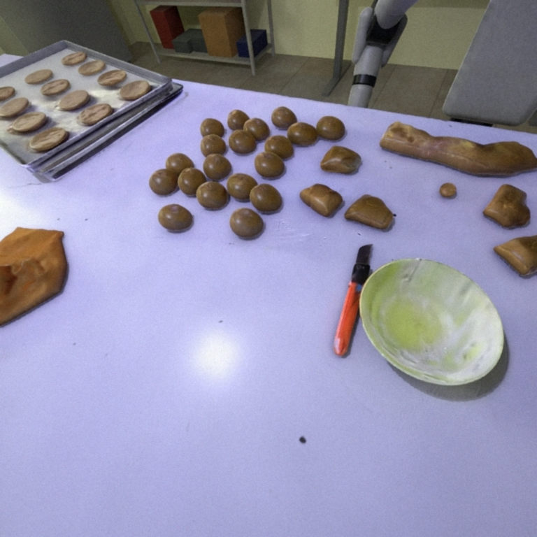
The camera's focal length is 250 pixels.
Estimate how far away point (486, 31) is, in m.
0.466
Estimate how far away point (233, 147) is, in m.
0.578
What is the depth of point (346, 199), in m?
0.487
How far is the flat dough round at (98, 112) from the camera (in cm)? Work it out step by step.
Real size ~ 9.2 cm
Edges: (80, 121), (111, 106)
Apparent size = sqrt((111 - 80)**2 + (121 - 106)**2) = 34 px
Depth = focal length * real size / apparent size = 250 * 9.2 / 34 = 67.6 cm
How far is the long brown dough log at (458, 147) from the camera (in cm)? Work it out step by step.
Real size ~ 5.7 cm
Edges: (455, 168), (460, 137)
Apparent size = sqrt((460 - 455)**2 + (168 - 137)**2) = 31 px
Depth = focal length * real size / apparent size = 250 * 5.7 / 31 = 46.0 cm
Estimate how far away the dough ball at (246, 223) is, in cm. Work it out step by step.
Real size ~ 6.1 cm
Edges: (233, 211), (257, 234)
Apparent size = sqrt((257 - 233)**2 + (234 - 211)**2) = 33 px
Depth = focal length * real size / apparent size = 250 * 6.1 / 33 = 46.2 cm
